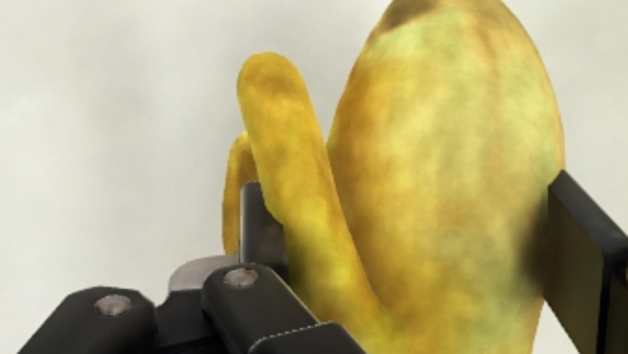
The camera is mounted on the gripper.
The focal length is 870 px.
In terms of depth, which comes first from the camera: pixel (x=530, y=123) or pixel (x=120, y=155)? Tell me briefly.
Looking at pixel (x=530, y=123) and pixel (x=120, y=155), the camera sits closer to pixel (x=530, y=123).

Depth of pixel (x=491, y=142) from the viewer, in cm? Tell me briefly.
Pixel (x=491, y=142) has a depth from the camera of 15.6 centimeters.

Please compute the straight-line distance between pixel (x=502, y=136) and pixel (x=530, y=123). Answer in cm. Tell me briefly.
The 3D distance between pixel (x=502, y=136) and pixel (x=530, y=123) comes to 0.7 centimeters.

